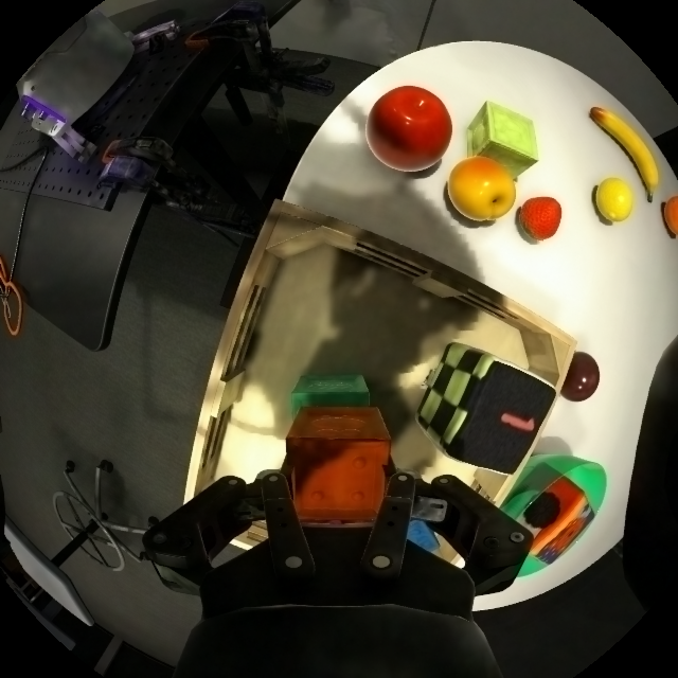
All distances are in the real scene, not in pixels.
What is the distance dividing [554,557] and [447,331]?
27.8cm

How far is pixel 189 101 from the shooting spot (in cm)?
20.2

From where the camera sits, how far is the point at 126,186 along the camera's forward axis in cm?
21.0

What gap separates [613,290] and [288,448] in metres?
0.415

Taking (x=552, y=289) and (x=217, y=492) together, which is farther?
(x=552, y=289)

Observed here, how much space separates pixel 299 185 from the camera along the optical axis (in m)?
0.231

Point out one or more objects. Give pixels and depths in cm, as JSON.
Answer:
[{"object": "red apple", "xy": [402, 126], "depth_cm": 16.6}, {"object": "orange block", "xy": [331, 443], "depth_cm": 13.5}, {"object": "red strawberry", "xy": [543, 218], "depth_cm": 19.6}, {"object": "yellow fruit", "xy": [477, 184], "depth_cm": 18.0}, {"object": "swivel chair", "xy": [100, 516], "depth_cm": 90.8}, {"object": "yellow lemon", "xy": [611, 200], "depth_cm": 19.5}]

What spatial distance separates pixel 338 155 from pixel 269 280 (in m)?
0.136

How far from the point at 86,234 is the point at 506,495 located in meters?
0.515

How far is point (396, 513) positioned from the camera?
0.087 meters

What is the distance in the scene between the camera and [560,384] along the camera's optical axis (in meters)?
0.197

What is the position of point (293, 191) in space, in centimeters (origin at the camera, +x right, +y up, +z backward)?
(-4.1, 13.4, -23.2)

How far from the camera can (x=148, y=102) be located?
18.8 cm

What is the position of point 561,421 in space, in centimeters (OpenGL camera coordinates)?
(26.7, -9.8, -25.7)

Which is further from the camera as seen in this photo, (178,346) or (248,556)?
(178,346)

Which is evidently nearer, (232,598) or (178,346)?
(232,598)

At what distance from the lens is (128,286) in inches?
37.63

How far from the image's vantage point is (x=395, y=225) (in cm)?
23.6
